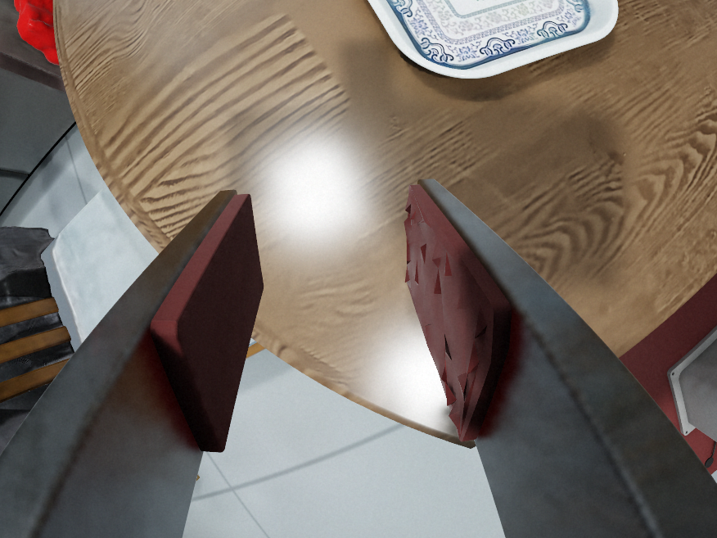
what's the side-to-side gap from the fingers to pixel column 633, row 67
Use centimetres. 19.2 cm right.
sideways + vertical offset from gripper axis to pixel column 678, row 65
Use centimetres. 23.3 cm right, 7.2 cm up.
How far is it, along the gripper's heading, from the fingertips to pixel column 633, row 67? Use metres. Approximately 0.129 m.
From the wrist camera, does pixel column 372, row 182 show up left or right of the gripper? Right.
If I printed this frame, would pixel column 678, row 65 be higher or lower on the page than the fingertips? Higher.
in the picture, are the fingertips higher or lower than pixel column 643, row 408 Higher.
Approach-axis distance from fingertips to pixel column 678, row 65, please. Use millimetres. Approximately 125 mm.
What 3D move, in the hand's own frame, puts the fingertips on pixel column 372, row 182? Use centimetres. 2.4 cm right, 2.5 cm down, 12.9 cm forward.
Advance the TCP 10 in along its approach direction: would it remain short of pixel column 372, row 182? No.
